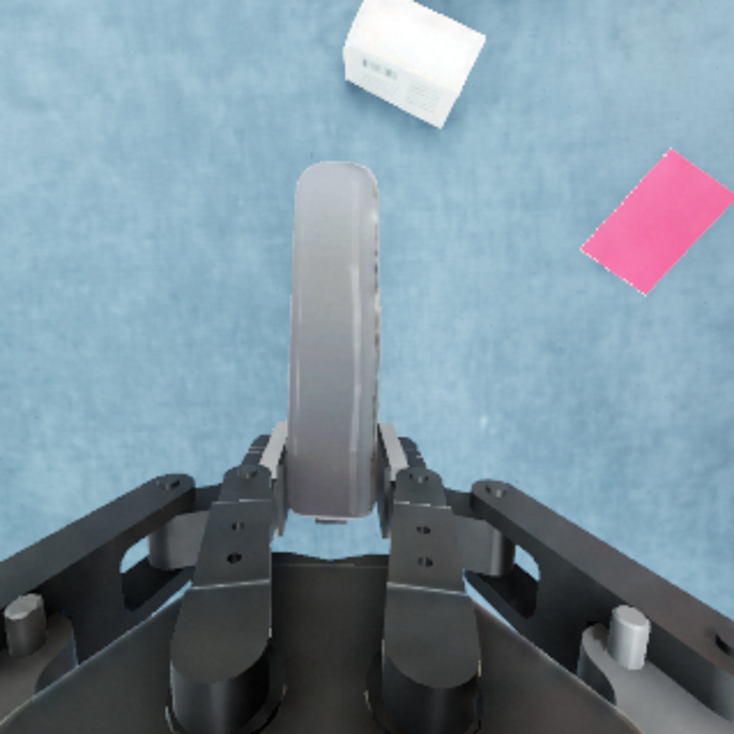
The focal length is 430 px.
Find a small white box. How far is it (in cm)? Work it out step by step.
Pixel: (392, 65)
Endpoints: (352, 28), (464, 82)
Size in the image = √((464 − 352)² + (82 − 28)²) = 124 px
True size ≈ 5.7 cm
Depth = focal length × true size / size in the image = 430 × 5.7 / 124 = 19.8 cm
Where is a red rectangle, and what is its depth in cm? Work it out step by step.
Pixel: (661, 208)
Endpoints: (614, 271), (704, 172)
Size in the image = √((704 − 614)² + (271 − 172)²) = 134 px
True size ≈ 7.1 cm
Depth = focal length × true size / size in the image = 430 × 7.1 / 134 = 22.8 cm
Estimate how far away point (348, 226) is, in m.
0.131
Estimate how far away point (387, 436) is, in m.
0.140
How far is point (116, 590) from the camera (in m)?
0.086
